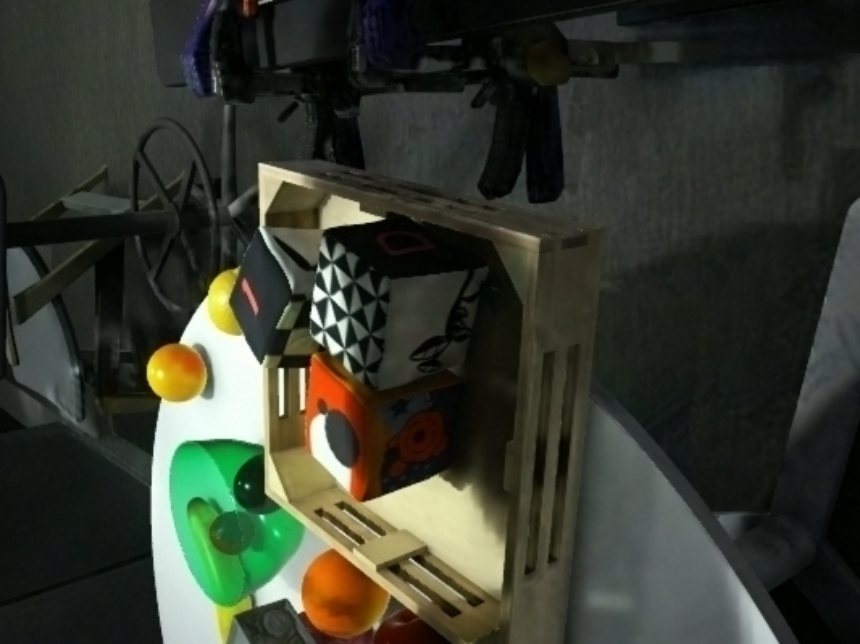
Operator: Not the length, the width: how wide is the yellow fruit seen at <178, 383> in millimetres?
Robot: approx. 58 mm
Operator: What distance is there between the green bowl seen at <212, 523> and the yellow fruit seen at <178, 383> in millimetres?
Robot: approx. 147 mm
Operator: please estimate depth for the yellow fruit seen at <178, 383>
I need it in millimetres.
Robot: approx. 918 mm
